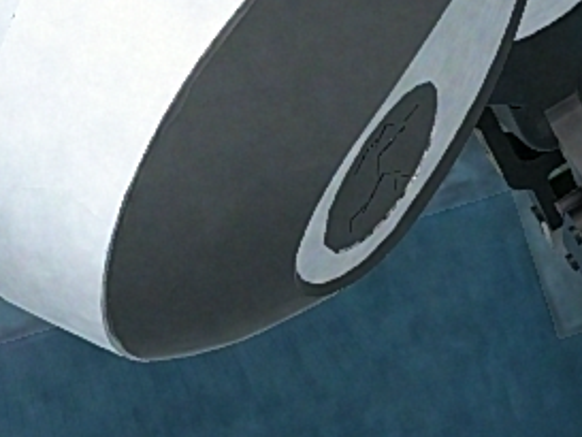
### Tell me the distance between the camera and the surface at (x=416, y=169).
0.438 m

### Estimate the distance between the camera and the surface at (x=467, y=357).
0.814 m

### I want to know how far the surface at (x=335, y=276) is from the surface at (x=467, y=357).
0.386 m

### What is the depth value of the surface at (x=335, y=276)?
0.433 m

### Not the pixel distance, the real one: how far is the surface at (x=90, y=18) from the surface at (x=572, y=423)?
0.440 m

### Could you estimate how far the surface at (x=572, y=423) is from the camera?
0.802 m

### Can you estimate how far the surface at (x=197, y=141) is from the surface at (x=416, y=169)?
0.060 m

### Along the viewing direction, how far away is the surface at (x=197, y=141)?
0.390 m

